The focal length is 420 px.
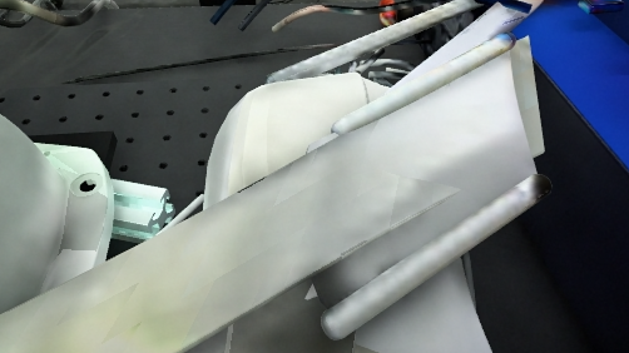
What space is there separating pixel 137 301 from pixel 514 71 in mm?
199

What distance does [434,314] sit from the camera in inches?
5.55

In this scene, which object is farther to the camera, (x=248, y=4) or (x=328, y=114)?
(x=248, y=4)

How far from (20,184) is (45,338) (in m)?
0.100

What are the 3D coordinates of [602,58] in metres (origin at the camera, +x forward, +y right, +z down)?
(0.244, 0.170, -0.070)

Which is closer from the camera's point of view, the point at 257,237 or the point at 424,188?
the point at 257,237

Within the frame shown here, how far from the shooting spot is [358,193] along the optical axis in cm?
14.7

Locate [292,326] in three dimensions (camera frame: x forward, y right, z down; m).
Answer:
(0.131, -0.007, 0.044)

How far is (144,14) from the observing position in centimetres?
41.1

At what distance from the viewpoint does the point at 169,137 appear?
300 mm

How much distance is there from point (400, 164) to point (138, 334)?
0.330 ft

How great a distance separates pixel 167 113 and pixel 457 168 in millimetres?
229

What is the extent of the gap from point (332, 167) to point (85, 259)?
0.131 metres

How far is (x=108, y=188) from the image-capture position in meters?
0.229

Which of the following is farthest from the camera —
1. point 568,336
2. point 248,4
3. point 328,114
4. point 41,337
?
point 248,4

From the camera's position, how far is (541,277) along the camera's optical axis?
0.848 feet

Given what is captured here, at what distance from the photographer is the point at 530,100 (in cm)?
20.3

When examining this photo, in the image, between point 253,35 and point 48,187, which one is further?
point 253,35

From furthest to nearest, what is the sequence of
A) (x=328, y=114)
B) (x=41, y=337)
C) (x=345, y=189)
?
(x=328, y=114), (x=345, y=189), (x=41, y=337)

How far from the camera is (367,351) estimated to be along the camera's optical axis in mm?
134

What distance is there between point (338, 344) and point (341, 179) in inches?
2.07

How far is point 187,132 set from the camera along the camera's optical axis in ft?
0.991

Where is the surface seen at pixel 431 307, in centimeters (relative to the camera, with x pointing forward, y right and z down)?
(14.2, 3.8, 4.2)
